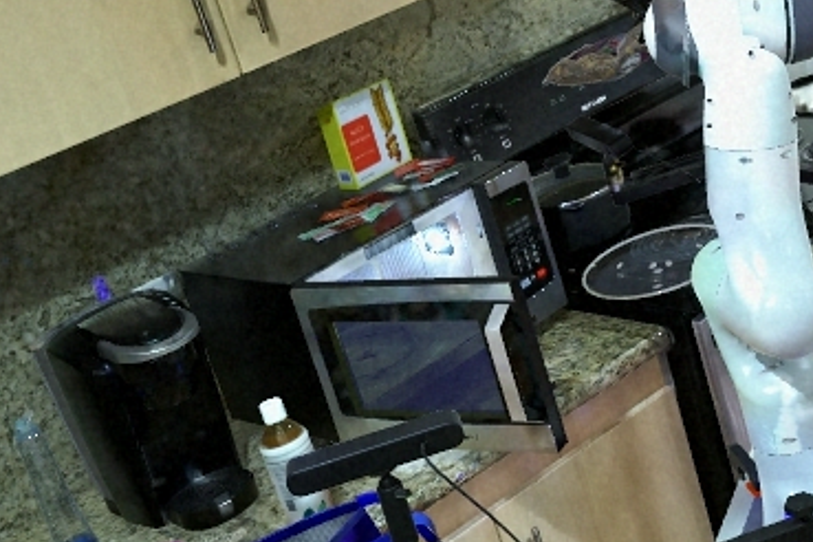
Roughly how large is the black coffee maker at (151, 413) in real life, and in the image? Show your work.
Actual span ≈ 29.9 cm
Edges: (107, 302), (181, 488)
Span in the image = √((181 - 107)² + (488 - 302)²) = 200 px
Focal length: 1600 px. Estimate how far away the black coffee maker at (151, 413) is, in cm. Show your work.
Distance = focal length · actual span / span in the image = 1600 · 29.9 / 200 = 239.2 cm
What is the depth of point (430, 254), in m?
2.659
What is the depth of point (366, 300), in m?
2.242
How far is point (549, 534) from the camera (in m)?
2.474
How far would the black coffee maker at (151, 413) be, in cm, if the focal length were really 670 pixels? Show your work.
Distance = focal length · actual span / span in the image = 670 · 29.9 / 200 = 100.2 cm
